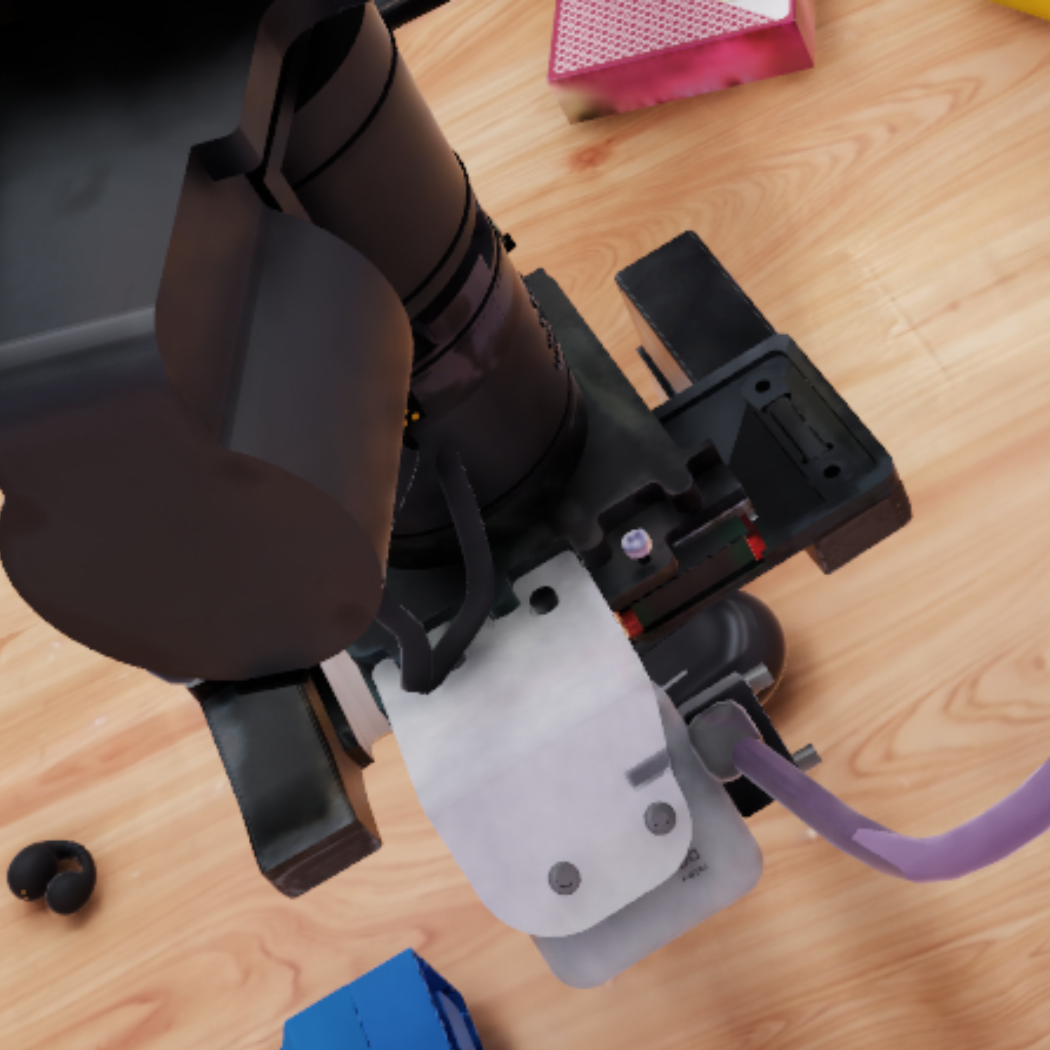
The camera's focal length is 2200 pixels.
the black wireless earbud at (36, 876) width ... 26 mm
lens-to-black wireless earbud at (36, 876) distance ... 651 mm
